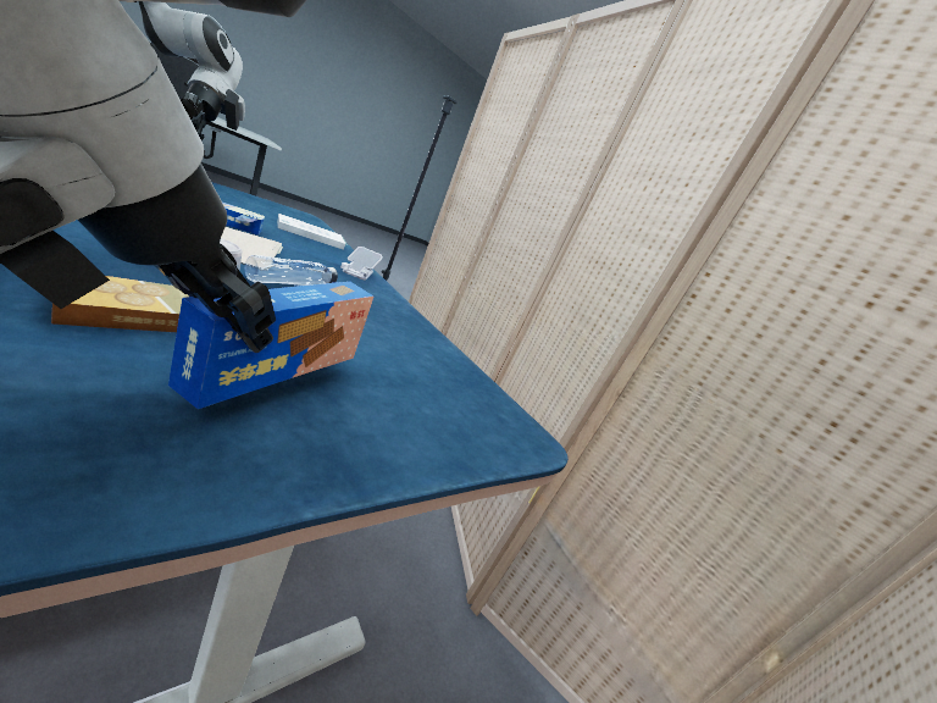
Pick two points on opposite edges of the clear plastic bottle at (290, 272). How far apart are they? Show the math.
True size ≈ 16.1 cm
Edge pixels: (245, 266), (331, 278)
Size in pixels = √((331 − 245)² + (278 − 266)²) = 87 px
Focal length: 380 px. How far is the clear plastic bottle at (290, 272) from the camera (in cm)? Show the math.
Depth = focal length × true size / size in pixels = 380 × 16.1 / 87 = 70.3 cm
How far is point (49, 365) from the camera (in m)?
0.340
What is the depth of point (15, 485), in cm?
24.6
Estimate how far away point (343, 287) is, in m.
0.474
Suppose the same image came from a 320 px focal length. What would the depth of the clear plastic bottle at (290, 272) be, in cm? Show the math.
Depth = focal length × true size / size in pixels = 320 × 16.1 / 87 = 59.2 cm
